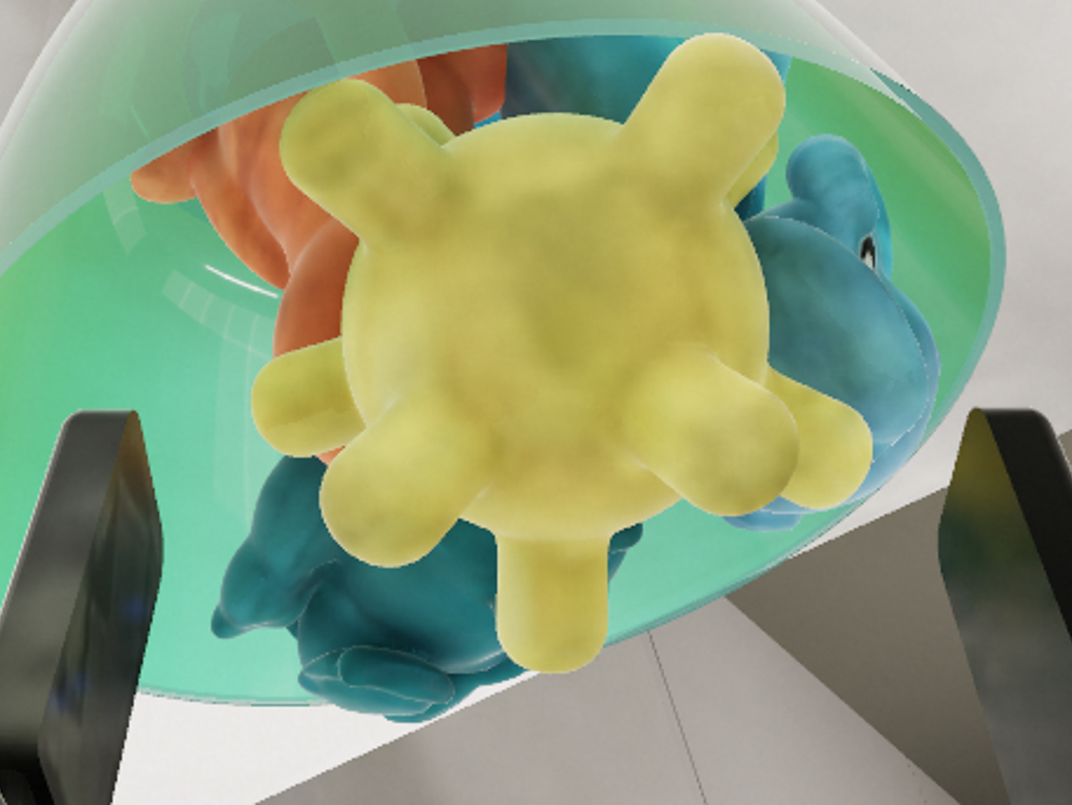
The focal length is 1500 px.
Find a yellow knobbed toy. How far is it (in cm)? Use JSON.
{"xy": [559, 336], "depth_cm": 14.7}
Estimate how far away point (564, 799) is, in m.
1.291
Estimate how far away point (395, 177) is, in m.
0.150
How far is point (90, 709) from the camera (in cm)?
12.2
